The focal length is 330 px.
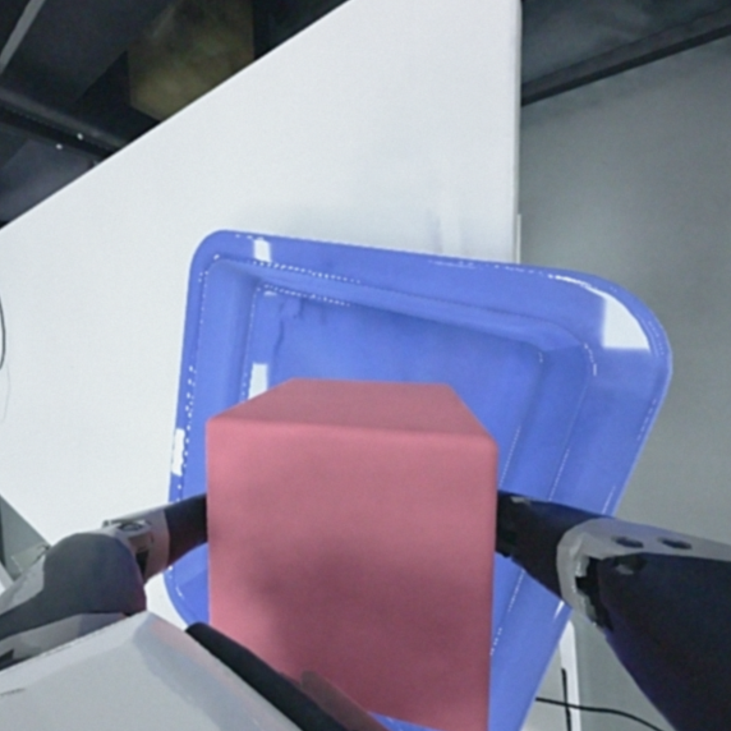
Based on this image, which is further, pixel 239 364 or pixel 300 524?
pixel 239 364

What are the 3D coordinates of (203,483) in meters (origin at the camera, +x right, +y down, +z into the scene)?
(-0.141, 0.098, 0.266)

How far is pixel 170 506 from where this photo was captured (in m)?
0.067

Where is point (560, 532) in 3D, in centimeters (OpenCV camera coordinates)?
(3.5, 3.1, 7.0)

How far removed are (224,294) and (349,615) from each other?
0.702 ft

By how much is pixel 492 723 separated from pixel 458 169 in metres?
0.259

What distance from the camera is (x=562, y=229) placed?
0.801 meters

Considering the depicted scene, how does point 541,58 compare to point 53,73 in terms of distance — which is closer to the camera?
point 53,73

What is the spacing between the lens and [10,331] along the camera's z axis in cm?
54.8

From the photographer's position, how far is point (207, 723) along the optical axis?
0.017 metres

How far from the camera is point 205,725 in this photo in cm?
1.7

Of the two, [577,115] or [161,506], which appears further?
[577,115]

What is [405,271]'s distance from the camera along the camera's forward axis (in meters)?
0.150

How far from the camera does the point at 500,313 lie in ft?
0.454

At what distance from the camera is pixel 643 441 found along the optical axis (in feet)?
0.412

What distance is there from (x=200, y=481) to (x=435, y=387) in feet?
0.785

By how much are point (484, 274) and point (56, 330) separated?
612 mm

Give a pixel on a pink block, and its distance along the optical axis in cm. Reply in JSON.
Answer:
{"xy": [330, 569], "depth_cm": 6.8}
